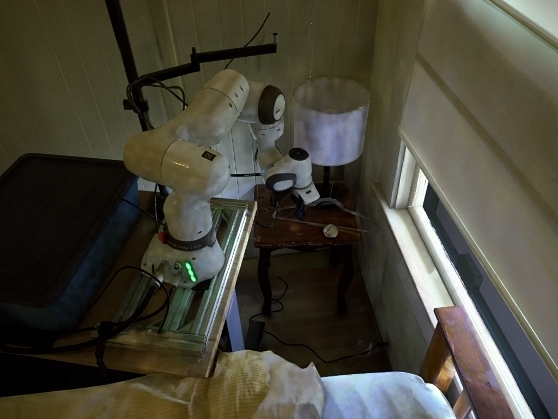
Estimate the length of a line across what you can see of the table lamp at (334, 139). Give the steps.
Physical size ≈ 25.9 cm
Endpoints: (293, 140), (364, 139)
Size in pixels = √((364 − 293)² + (140 − 139)²) = 71 px
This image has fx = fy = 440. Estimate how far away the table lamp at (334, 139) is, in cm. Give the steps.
Distance = focal length × physical size ÷ size in pixels = 440 × 25.9 ÷ 71 = 160.5 cm
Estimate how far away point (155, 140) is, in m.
0.946
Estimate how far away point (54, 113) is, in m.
1.676
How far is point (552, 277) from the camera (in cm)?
73.1
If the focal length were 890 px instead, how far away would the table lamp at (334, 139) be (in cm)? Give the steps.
Distance = focal length × physical size ÷ size in pixels = 890 × 25.9 ÷ 71 = 324.7 cm
